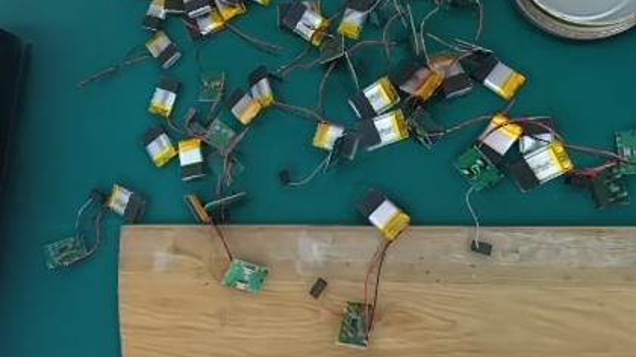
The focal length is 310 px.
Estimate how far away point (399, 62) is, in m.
0.23
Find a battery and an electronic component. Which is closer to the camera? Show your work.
Battery: pixel (161, 144), depth ≈ 24.9 cm
Electronic component: pixel (391, 224), depth ≈ 20.1 cm
Comparison: 20.1 < 24.9
Closer: electronic component
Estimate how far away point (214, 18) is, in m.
0.26
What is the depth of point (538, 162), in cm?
18.9
